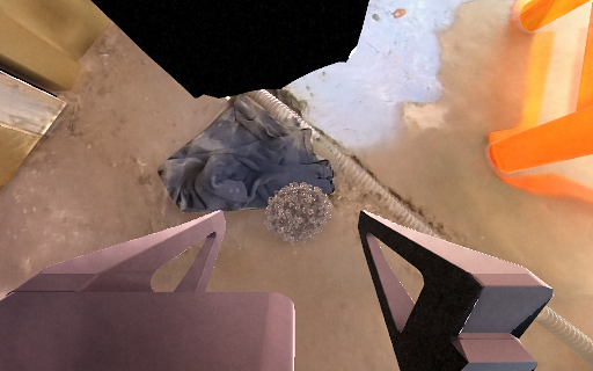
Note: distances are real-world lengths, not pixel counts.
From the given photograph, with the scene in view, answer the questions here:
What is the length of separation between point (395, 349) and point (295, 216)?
0.435ft

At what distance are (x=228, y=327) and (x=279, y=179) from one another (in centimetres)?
19.5

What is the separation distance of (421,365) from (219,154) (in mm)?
238

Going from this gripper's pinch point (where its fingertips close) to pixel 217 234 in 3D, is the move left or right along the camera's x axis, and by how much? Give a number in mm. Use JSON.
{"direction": "left", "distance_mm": 46}

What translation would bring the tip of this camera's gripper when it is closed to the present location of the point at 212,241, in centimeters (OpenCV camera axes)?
(-4.7, 1.1, -1.5)

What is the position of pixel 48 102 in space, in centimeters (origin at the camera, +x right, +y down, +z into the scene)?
(-32.6, -10.9, 24.2)

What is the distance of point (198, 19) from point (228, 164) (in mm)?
220

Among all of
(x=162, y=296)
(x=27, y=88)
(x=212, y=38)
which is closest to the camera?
(x=212, y=38)

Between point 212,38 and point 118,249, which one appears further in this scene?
point 118,249

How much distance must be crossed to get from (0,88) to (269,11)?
1.279 ft

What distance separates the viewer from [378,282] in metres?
0.10

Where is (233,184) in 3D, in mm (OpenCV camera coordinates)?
(-75, -1, 220)

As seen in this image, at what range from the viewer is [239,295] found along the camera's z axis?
4.3cm

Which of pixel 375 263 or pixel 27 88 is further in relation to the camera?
pixel 27 88

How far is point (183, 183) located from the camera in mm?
218

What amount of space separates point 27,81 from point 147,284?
37.9 cm

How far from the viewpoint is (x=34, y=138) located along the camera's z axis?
245mm

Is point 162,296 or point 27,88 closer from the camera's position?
point 162,296

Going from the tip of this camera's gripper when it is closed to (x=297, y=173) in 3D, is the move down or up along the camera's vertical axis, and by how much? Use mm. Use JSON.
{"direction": "up", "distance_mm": 37}

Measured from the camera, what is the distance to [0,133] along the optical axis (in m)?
0.22

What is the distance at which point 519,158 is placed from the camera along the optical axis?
22.2 cm

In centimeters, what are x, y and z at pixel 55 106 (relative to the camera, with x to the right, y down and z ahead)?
(-32.6, -10.7, 24.9)

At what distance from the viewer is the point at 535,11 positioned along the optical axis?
0.27 metres

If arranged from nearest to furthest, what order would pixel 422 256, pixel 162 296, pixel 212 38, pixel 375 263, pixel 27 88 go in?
pixel 212 38 → pixel 162 296 → pixel 422 256 → pixel 375 263 → pixel 27 88

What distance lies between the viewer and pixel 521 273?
49 mm

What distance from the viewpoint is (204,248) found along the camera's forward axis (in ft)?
0.35

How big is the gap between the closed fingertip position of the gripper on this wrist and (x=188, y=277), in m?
0.07
